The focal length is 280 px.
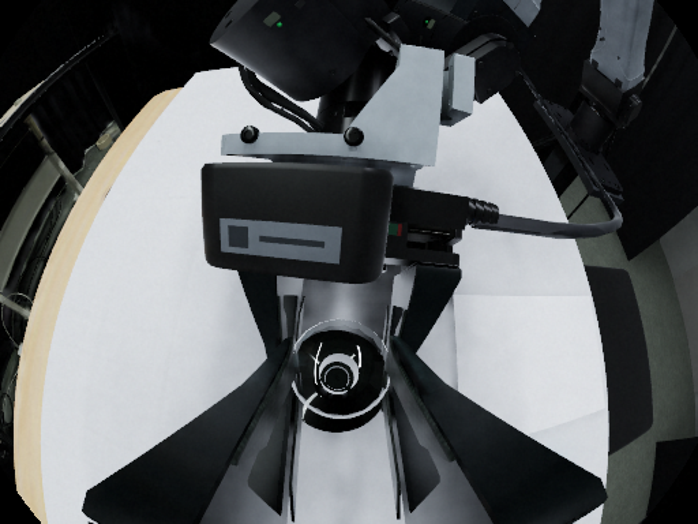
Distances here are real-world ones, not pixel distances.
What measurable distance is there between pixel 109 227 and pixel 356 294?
0.796ft

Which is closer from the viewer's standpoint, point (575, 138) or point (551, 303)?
point (551, 303)

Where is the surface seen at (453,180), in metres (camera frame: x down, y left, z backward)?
(-0.075, -0.096, -0.237)

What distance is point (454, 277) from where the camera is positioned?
0.363ft

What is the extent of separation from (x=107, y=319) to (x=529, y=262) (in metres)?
0.35

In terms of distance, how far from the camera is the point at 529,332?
172mm

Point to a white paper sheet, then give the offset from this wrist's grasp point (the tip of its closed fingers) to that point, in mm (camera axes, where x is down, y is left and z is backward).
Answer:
(530,392), offset (59, -131, -56)

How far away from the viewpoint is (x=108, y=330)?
15.5cm

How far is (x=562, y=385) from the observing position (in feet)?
0.50

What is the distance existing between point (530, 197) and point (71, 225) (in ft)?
1.74

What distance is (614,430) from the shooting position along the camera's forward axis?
26.7 centimetres

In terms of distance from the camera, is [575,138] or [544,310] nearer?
[544,310]

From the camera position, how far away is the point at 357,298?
18.1 cm

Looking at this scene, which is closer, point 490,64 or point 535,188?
point 490,64

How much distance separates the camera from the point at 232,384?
150mm

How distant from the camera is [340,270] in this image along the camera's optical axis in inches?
2.10

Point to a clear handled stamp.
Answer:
(334, 352)

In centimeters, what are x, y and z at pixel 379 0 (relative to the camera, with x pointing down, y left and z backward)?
(-12.0, -1.4, -8.7)

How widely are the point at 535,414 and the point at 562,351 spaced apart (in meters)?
0.06
